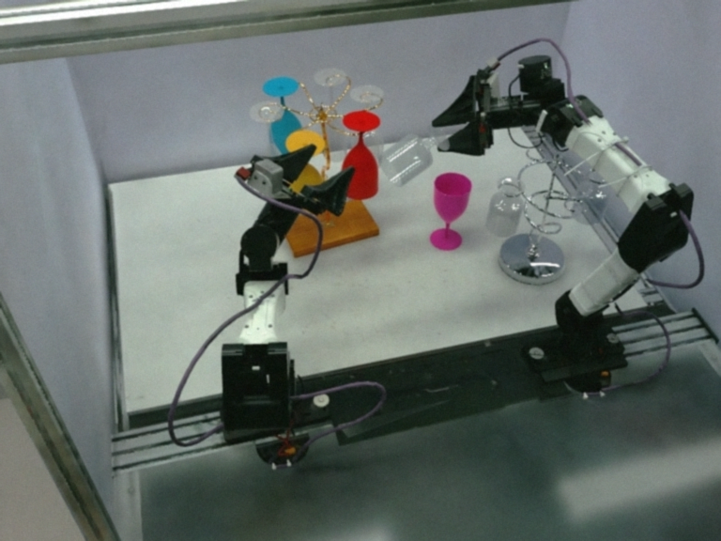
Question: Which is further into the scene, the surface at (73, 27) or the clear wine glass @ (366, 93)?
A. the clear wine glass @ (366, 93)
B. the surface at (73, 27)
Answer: A

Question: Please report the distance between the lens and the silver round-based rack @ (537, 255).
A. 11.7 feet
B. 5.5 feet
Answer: B

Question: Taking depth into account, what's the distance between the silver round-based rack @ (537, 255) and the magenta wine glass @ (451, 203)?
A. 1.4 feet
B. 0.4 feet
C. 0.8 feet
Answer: C

